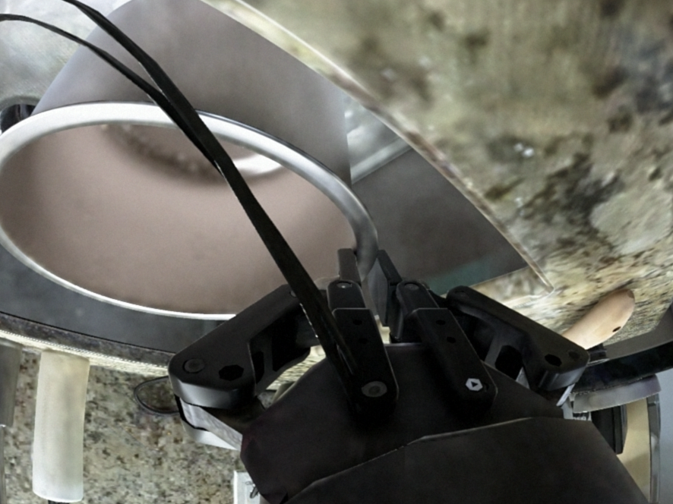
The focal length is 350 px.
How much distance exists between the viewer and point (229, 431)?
76 mm

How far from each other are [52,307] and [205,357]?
0.341 meters

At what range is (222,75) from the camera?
101 mm

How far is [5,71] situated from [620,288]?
0.441 metres

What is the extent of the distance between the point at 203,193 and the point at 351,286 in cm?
20.1

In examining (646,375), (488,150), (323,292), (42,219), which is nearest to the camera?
(488,150)

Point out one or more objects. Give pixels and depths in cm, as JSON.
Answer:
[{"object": "white soap bottle", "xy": [49, 437], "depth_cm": 24.9}, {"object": "wooden spatula", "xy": [601, 322], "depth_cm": 16.2}]

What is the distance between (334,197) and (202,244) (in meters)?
0.176

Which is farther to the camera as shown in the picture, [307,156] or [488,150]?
[307,156]

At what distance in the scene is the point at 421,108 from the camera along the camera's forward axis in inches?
2.25

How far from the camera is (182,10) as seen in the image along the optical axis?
0.112 m

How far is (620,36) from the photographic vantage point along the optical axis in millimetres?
38

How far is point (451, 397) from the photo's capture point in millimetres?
77

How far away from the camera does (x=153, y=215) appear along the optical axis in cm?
24.9

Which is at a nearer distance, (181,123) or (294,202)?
(181,123)

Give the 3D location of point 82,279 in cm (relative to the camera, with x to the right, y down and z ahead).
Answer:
(-16.5, 1.7, 18.7)

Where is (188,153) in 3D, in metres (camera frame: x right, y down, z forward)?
(-0.119, -0.081, 0.263)

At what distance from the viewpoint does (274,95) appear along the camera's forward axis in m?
0.112
